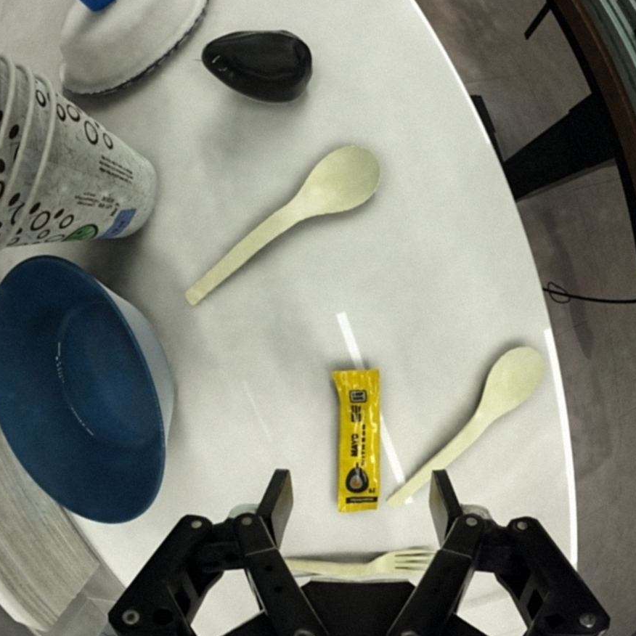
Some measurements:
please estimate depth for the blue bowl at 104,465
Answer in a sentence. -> It's roughly 20.5 cm from the lens.
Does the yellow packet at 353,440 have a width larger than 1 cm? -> Yes.
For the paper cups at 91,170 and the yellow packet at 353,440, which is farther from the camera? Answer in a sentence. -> I'd go with the yellow packet.
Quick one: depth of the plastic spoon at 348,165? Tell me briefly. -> Somewhere near 19.4 cm.
